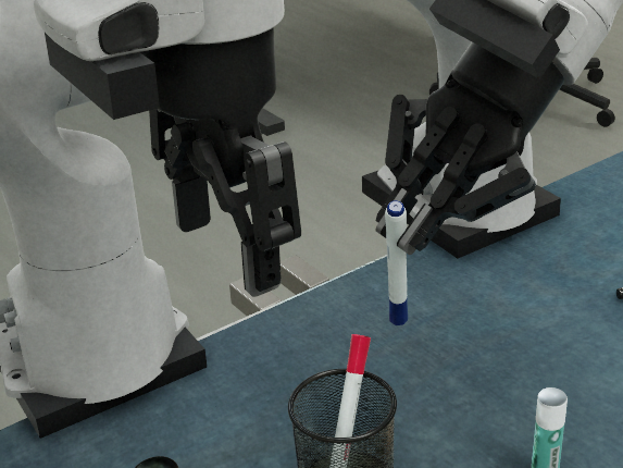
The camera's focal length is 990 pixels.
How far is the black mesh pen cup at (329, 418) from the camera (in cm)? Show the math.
Real span ≈ 8.5 cm
Edges: (290, 418), (394, 418)
Span in pixels = 394 − 290 = 104 px
Distance from the camera = focal length × real span ÷ span in pixels = 990 × 8.5 ÷ 104 = 80.9 cm
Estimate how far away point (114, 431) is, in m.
0.928
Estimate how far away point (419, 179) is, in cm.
75.5
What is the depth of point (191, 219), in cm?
66.2
